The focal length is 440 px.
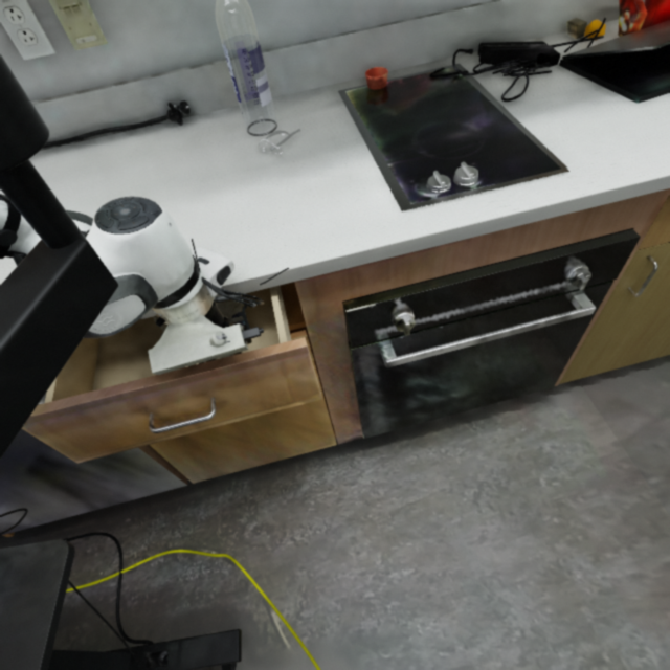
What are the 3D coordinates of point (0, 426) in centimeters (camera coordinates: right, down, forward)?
(-9.9, 2.7, 12.9)

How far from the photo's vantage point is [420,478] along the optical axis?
1.35m

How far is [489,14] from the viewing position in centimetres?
106.3

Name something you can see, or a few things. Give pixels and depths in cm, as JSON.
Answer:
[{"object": "black cable", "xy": [176, 118], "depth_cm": 104.8}, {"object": "laptop", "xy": [638, 80], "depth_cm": 92.4}, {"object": "water bottle", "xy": [248, 56], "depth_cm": 85.7}, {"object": "oven door", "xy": [422, 357], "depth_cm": 93.2}, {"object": "power brick", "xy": [504, 57], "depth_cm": 104.8}]

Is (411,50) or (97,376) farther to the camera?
(411,50)

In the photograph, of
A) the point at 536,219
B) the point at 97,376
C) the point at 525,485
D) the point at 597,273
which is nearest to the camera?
the point at 536,219

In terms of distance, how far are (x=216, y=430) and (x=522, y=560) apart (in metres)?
0.90

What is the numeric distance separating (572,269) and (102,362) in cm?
95.6

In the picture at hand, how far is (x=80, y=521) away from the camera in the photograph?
4.546 feet

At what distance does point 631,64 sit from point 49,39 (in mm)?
1261

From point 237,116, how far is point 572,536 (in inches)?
55.68

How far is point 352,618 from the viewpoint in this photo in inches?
45.27

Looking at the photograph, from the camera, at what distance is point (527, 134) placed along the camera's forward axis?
865 mm

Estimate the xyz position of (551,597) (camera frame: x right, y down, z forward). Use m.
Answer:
(0.559, 0.678, 1.128)

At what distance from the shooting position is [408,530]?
126.2 centimetres

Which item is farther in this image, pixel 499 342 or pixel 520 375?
pixel 520 375

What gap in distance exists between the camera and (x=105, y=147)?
1.04 meters

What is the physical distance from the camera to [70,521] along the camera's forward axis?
1389 mm
